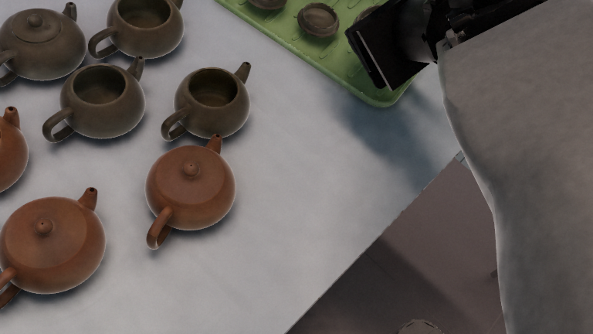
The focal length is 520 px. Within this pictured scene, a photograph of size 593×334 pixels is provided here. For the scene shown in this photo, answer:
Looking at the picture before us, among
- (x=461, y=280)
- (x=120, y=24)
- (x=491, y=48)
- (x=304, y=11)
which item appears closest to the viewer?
(x=491, y=48)

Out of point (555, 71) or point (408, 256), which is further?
point (408, 256)

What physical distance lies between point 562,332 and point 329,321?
1.09 meters

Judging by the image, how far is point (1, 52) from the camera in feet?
1.65

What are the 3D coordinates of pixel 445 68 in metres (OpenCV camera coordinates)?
(0.088, -0.058, 0.309)

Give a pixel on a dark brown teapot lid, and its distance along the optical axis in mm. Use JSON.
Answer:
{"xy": [45, 22], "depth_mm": 508}

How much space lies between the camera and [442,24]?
41.0 cm

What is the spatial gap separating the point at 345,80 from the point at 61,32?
11.91 inches

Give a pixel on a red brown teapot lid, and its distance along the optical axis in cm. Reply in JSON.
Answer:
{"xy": [203, 168], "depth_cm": 45.9}

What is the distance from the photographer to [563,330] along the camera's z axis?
171 mm

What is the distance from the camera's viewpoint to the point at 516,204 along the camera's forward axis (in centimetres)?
22.2

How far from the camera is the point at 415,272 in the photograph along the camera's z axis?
1.32 m

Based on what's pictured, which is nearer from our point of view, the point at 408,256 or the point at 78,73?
the point at 78,73

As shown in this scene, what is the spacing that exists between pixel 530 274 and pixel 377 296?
3.659 feet

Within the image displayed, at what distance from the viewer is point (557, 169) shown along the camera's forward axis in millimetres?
213

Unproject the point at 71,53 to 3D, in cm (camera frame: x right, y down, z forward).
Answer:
(-22.1, -11.1, 51.5)

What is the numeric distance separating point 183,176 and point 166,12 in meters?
0.23

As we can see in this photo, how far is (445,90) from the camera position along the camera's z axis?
0.950ft

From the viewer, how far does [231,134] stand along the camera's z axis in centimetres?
52.3
